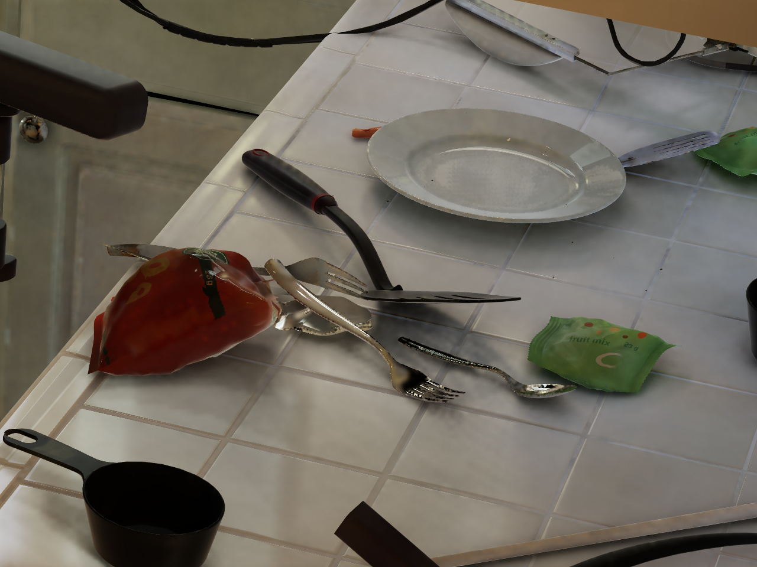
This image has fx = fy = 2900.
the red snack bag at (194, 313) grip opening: 0.08 m
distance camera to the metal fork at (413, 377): 2.03 m
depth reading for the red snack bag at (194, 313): 1.98 m
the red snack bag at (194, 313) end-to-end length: 0.13 m
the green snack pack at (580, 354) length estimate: 0.09 m
